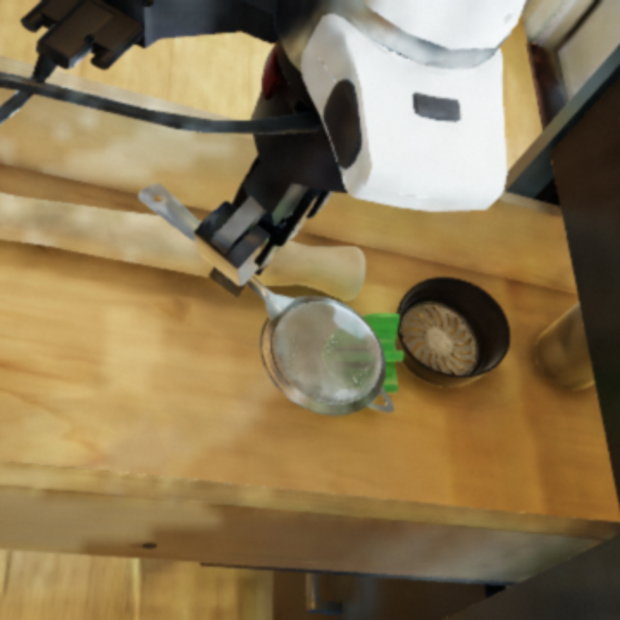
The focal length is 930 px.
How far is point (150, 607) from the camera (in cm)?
111.5
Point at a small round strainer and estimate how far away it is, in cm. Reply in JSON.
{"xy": [341, 384], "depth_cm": 51.8}
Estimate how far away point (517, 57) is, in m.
2.024
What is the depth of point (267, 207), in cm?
42.8
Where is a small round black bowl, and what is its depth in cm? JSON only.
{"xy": [460, 302], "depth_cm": 73.8}
